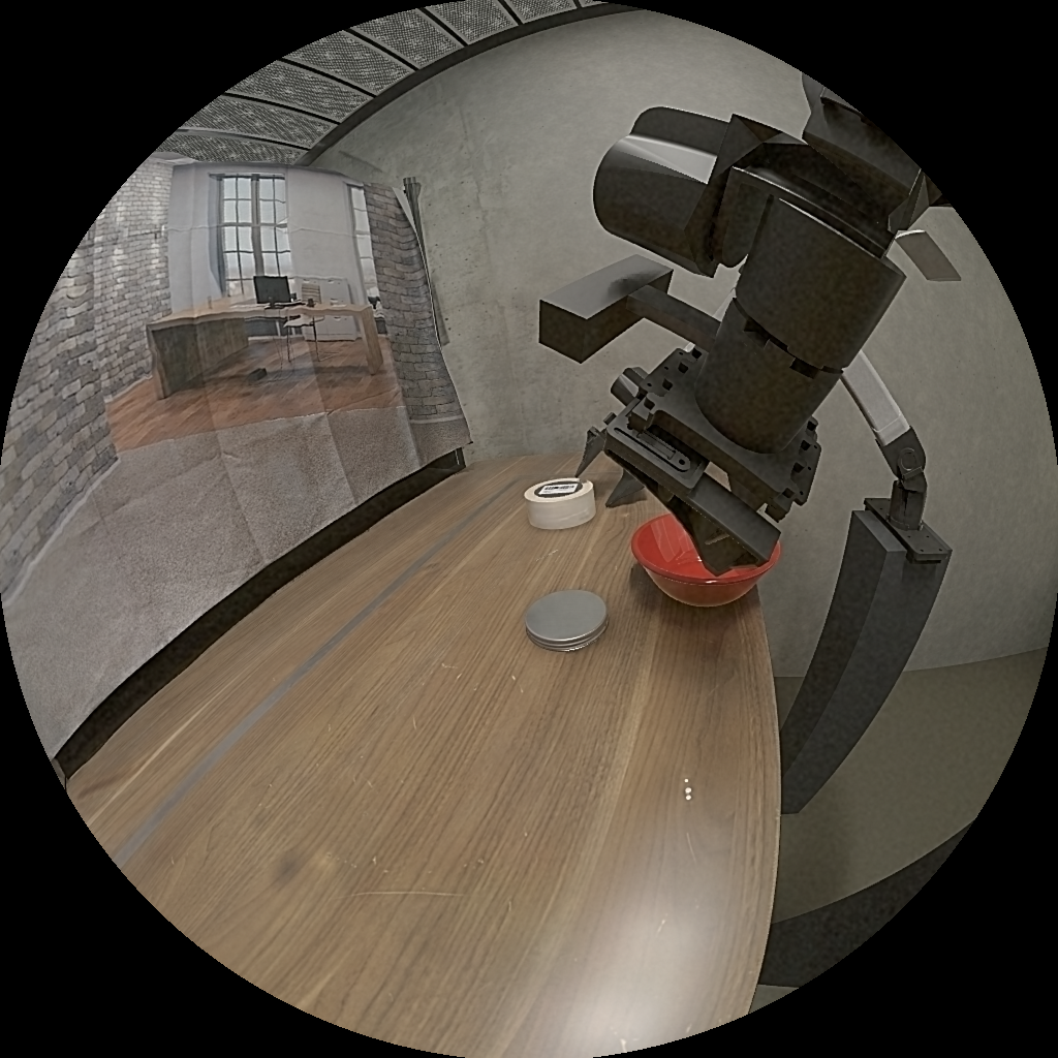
Edge to edge, the silver jar lid near (578, 612) spans 8.1 cm.
From the lens, the cream tape roll near (566, 500) is about 55.9 cm away.
The camera sees the silver jar lid near (578, 612) at a depth of 35.7 cm.
For the cream tape roll near (566, 500), the width is 11.1 cm.
The distance of the silver jar lid near (578, 612) from the cream tape roll near (566, 500) is about 23.9 cm.
